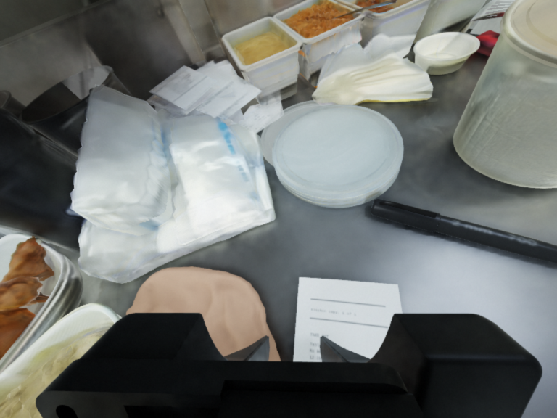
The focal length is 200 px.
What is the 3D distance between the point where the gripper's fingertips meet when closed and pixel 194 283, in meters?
0.105

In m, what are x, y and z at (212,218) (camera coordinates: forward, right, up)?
(0.200, -0.067, -0.010)

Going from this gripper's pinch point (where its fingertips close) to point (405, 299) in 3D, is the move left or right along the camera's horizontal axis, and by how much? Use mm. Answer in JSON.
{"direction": "right", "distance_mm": 89}

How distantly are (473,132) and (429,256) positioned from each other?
12.2 centimetres

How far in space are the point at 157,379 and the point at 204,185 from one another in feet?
0.644

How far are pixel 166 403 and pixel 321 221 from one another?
0.183 metres

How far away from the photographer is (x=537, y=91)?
124 mm

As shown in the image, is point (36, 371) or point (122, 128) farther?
point (122, 128)

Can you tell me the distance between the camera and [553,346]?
0.125 meters

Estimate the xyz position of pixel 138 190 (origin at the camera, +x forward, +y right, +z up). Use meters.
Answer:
(0.191, -0.136, 0.018)

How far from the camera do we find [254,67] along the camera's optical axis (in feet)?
0.834

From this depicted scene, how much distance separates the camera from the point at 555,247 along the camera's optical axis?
139 millimetres

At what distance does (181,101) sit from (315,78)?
198 millimetres

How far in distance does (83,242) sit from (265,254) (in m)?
0.195

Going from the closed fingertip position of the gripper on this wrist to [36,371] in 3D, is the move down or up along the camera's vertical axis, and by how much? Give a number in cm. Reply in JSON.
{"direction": "down", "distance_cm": 2.3}

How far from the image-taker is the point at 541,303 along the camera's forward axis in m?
0.137

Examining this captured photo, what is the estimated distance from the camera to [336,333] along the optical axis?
5.90 inches

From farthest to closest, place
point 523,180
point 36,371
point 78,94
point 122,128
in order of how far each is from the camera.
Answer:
point 78,94
point 122,128
point 523,180
point 36,371

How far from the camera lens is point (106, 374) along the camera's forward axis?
0.033 m

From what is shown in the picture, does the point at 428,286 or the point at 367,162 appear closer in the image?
the point at 428,286

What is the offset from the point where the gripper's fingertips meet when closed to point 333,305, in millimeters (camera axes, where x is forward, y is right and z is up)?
(22, 33, 14)

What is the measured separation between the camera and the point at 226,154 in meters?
0.227

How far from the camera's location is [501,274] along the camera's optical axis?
0.149 meters

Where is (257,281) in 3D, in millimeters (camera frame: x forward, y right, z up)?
(184, -19, -69)

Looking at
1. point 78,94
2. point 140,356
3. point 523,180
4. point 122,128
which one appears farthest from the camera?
point 78,94

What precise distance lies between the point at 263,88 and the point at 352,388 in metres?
0.332

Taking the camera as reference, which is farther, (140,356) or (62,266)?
(62,266)
